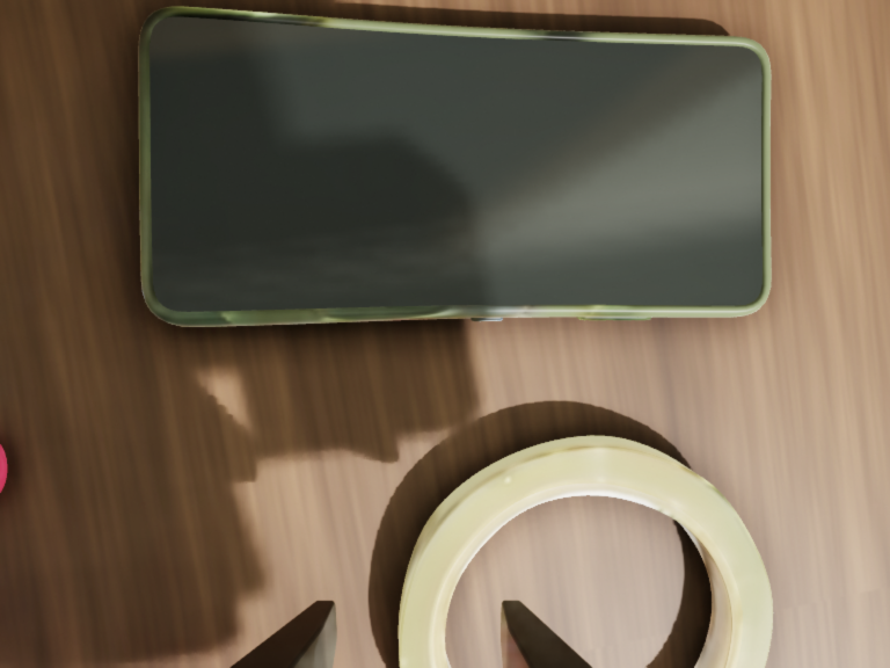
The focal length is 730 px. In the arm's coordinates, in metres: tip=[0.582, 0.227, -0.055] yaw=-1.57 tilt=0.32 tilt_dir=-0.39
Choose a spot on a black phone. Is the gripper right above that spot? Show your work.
Black phone: pixel (357, 164)
Going straight down, the gripper lands at: (405, 553)
Gap right in the image ≈ -0.012 m
Gap up in the image ≈ 0.103 m
Image right, in the arm's axes = (cos(yaw), sin(yaw)) = (cos(-1.57), sin(-1.57)) = (0.001, -1.000)
Image up, in the arm's axes = (-sin(yaw), cos(yaw)) = (1.000, 0.001)
Move = gap right × image right + gap up × image up = -0.012 × (0.001, -1.000) + 0.103 × (1.000, 0.001) = (0.103, 0.012) m
Target = tip + move = (0.582, 0.227) + (0.103, 0.012) = (0.685, 0.239) m
Distance to move = √(0.103² + 0.012²) = 0.104 m
Lined up (within 0.02 m)? 0.104 ≥ 0.02, so no
